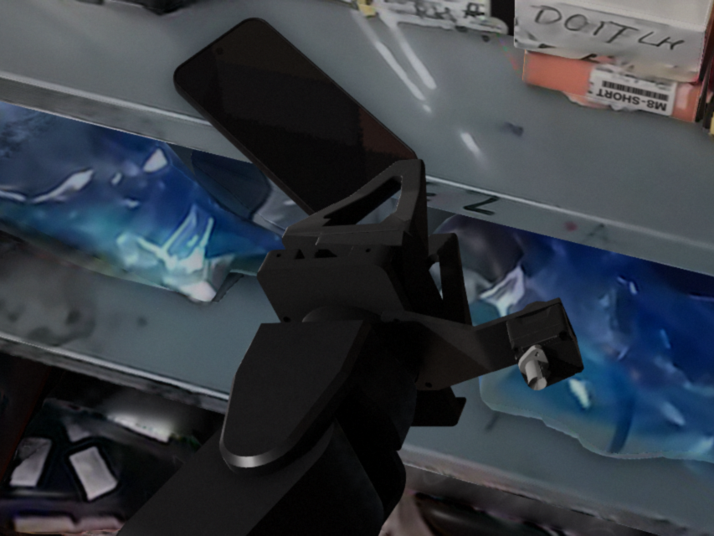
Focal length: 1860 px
In terms of distance from the camera, does point (361, 240) exceed point (687, 412)? (Y/N)
N

Estimate the distance from the camera to the black smartphone at (222, 86). Roughly is fine. Write numbers in words.
one hundred thirteen centimetres

What's the camera depth reading for point (17, 391)? Roughly is fine. Write numbers in words.
one hundred ninety-six centimetres

